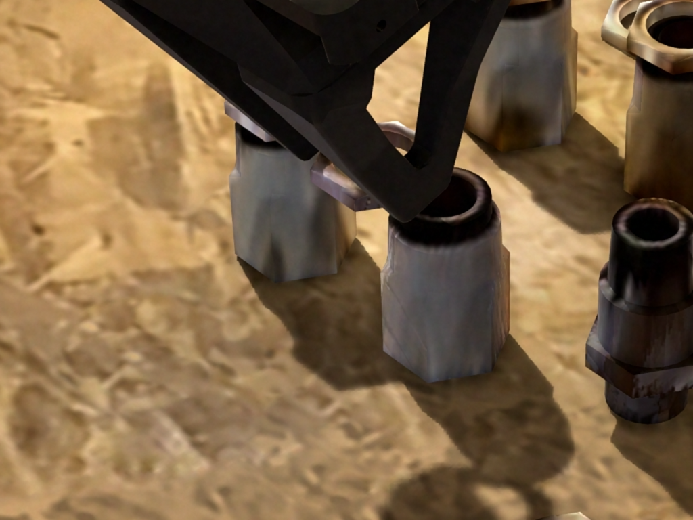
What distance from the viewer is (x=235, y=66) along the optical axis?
0.575m

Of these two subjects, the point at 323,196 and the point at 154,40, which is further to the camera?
the point at 323,196

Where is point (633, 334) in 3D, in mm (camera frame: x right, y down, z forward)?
(62, 16, 599)

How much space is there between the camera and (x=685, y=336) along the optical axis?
1.971 ft

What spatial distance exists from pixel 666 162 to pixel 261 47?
0.574 feet

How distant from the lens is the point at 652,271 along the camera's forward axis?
1.932 ft

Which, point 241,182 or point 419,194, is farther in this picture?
point 241,182

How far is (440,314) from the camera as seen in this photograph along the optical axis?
61.8cm

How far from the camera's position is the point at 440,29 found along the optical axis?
1.841ft

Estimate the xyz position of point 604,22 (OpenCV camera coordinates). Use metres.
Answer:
(0.068, -0.063, 0.730)

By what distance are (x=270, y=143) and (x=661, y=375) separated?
106mm

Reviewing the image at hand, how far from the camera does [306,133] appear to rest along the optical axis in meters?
0.540

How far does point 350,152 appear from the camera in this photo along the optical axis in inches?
21.39

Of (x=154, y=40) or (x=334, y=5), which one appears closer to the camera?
(x=334, y=5)

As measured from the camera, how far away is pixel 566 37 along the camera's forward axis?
0.681m

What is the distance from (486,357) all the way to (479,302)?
0.67 inches

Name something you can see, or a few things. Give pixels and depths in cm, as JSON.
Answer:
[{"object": "lock ring", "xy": [665, 55], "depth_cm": 64.4}]
